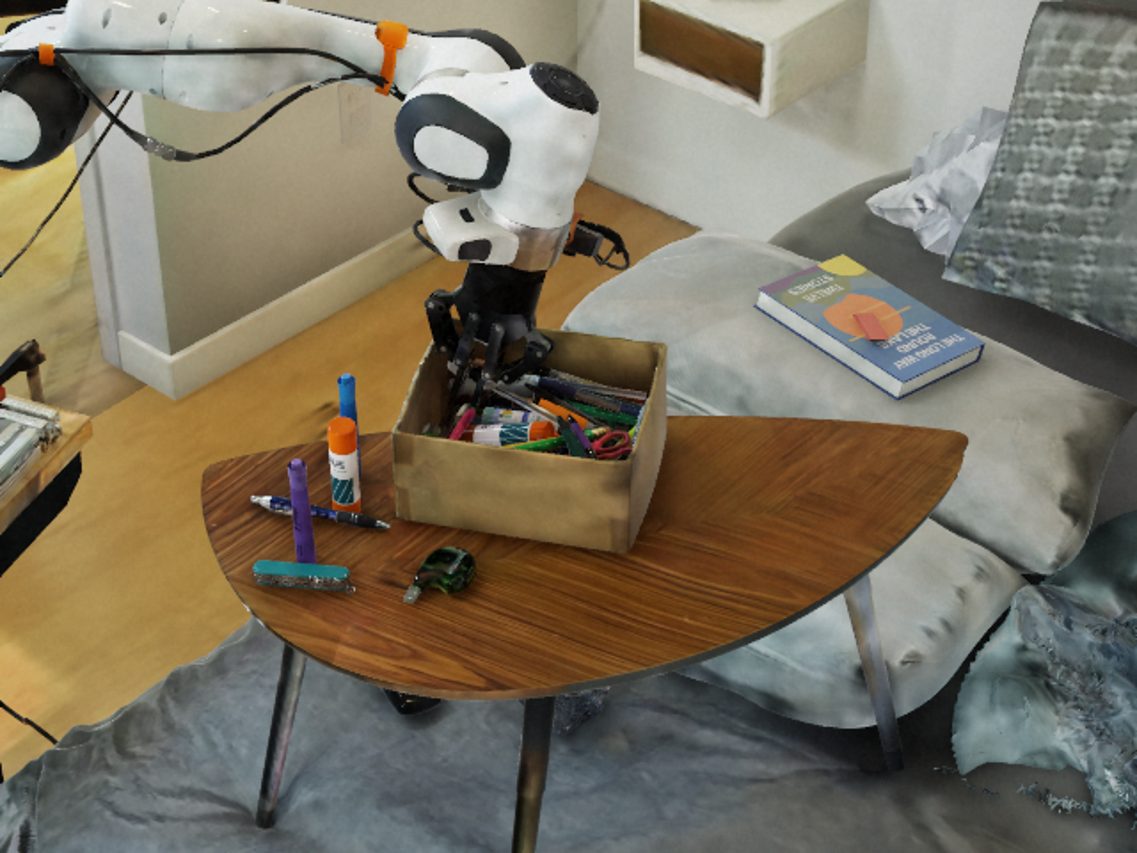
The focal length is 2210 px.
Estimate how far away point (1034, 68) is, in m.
3.30
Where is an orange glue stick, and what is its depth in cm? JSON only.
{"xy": [347, 477], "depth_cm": 210.5}
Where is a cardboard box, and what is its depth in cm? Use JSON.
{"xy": [581, 487], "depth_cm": 205.8}
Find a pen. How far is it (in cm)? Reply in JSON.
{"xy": [624, 407], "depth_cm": 219.3}
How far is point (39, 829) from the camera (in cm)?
249.1
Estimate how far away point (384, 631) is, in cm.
200.9
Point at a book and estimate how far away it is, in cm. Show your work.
Position in the image: (825, 301)
Opposite edges: (787, 275), (948, 376)
Span in pixels = √((948 - 787)² + (376 - 275)²) = 190 px
Actual span ≈ 24.5 cm
Distance = focal length · actual span / span in pixels = 2210 · 24.5 / 190 = 285.0 cm
